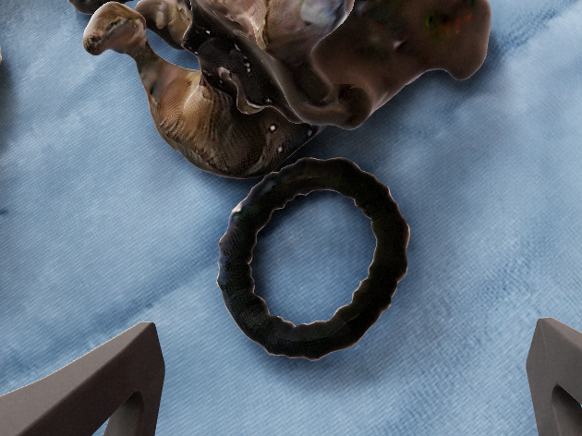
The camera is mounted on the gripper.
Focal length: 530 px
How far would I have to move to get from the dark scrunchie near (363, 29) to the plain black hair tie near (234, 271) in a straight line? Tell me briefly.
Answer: Close to 0.077 m.
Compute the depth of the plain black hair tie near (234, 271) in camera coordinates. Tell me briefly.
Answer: 0.153 m, roughly.
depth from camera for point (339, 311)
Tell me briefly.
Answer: 0.146 m or so.
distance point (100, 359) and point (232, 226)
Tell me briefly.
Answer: 0.078 m or so.
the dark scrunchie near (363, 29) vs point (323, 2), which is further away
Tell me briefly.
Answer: The dark scrunchie near (363, 29).
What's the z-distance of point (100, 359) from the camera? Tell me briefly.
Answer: That's 0.083 m.
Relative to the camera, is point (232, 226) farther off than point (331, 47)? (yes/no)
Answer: yes
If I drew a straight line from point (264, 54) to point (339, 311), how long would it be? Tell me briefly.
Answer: It comes to 0.072 m.
